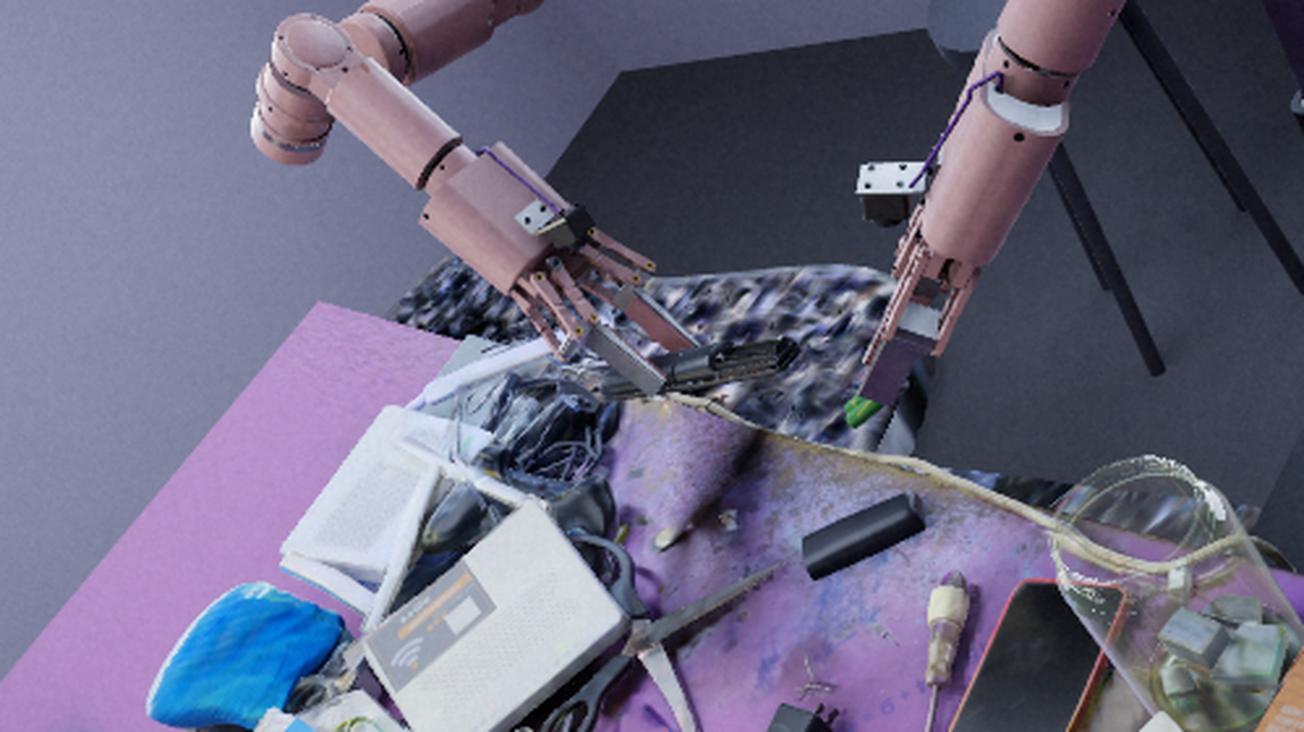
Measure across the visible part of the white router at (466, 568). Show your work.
Real span ~ 19.6 cm
Edges: (350, 667), (540, 507)
Apparent span = sqrt((540 - 350)**2 + (667 - 507)**2) = 248 px
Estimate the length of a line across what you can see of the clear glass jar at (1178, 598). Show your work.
Real span ~ 8.8 cm
Edges: (1105, 653), (1254, 543)
Apparent span = sqrt((1254 - 1105)**2 + (653 - 543)**2) = 185 px
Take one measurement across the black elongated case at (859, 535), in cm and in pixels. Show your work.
Real span ~ 9.0 cm
Edges: (802, 561), (922, 508)
Apparent span = sqrt((922 - 802)**2 + (561 - 508)**2) = 131 px
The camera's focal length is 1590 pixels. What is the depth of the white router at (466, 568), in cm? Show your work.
Distance from the camera = focal length * real span / apparent span = 1590 * 19.6 / 248 = 125.7 cm
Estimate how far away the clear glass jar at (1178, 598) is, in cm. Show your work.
Distance from the camera = focal length * real span / apparent span = 1590 * 8.8 / 185 = 75.6 cm
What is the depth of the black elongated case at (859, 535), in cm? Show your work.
Distance from the camera = focal length * real span / apparent span = 1590 * 9.0 / 131 = 109.2 cm
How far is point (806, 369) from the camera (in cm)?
283.5
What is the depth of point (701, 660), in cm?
111.2
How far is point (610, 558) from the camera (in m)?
1.229
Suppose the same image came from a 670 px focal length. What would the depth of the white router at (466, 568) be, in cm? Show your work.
Distance from the camera = focal length * real span / apparent span = 670 * 19.6 / 248 = 53.0 cm
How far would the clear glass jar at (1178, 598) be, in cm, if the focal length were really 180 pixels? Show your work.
Distance from the camera = focal length * real span / apparent span = 180 * 8.8 / 185 = 8.6 cm
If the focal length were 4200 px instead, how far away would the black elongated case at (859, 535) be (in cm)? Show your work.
Distance from the camera = focal length * real span / apparent span = 4200 * 9.0 / 131 = 288.5 cm
